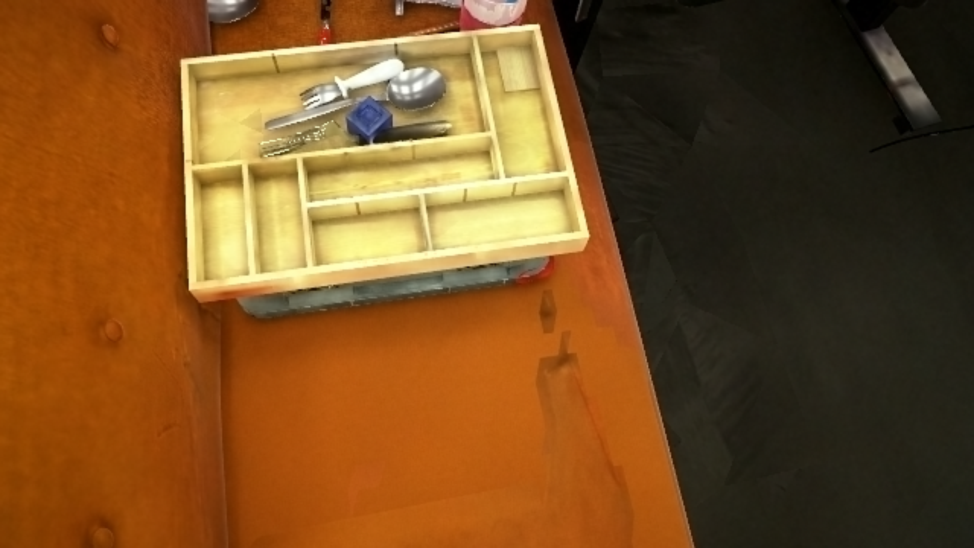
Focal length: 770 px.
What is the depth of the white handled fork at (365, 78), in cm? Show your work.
Physical size ≈ 13.5 cm
Opposite edges: (301, 99), (404, 67)
Size in the image = √((404 − 301)² + (99 − 67)²) = 108 px
Depth = focal length × physical size / size in the image = 770 × 13.5 / 108 = 96.2 cm
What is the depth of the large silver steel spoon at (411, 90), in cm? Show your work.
Physical size ≈ 7.5 cm
Opposite edges: (389, 102), (442, 75)
Size in the image = √((442 − 389)² + (102 − 75)²) = 59 px
Depth = focal length × physical size / size in the image = 770 × 7.5 / 59 = 97.9 cm
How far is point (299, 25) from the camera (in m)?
1.142
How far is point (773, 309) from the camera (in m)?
1.552
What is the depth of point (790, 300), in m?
1.564
